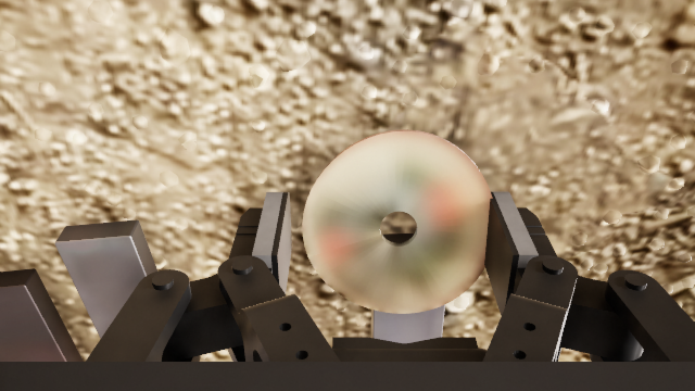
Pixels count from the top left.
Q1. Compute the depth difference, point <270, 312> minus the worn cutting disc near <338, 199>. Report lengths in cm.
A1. -5.6cm.

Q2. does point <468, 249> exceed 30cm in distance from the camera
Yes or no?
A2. No.

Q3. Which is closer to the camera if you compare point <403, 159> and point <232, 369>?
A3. Point <232, 369>.

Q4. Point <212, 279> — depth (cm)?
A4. 16.0cm.

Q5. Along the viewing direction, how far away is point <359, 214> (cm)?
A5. 19.1cm.

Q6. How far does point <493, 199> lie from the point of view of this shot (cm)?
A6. 18.8cm.

